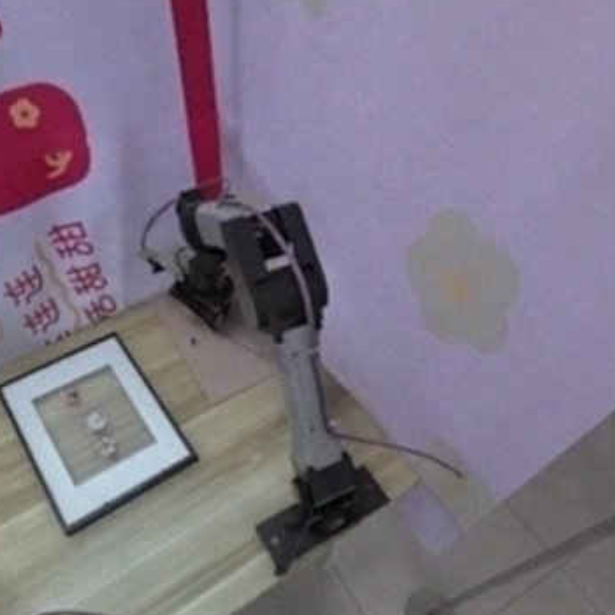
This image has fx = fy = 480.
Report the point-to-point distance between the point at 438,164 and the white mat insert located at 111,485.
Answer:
About 0.631 meters, straight-line.
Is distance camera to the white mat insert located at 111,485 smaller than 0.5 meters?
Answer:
No.
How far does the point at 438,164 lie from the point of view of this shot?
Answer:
Somewhere near 0.536 meters.
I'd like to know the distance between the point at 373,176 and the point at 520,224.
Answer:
Best guess: 0.211 meters.
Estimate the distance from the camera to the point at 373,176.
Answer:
Estimated at 0.631 meters.
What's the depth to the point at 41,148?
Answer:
It's roughly 0.727 meters from the lens.
